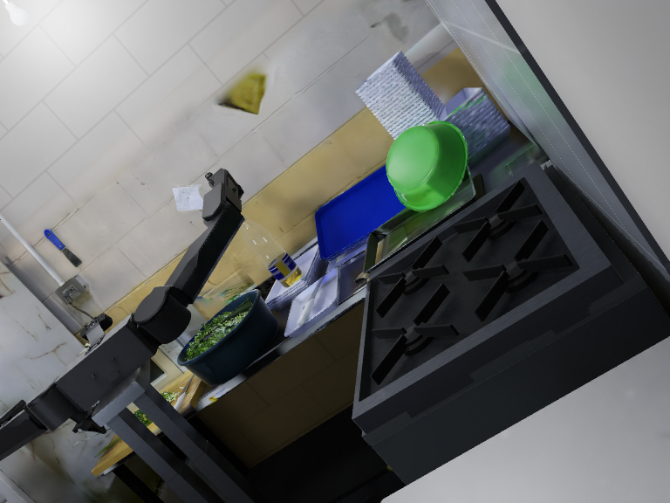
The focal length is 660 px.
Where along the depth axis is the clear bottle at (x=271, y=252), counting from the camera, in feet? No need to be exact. 8 feet
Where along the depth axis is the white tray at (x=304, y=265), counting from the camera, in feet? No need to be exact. 9 feet
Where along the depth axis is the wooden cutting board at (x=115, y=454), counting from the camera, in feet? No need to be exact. 8 feet
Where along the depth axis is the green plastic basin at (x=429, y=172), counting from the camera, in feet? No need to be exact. 7 feet
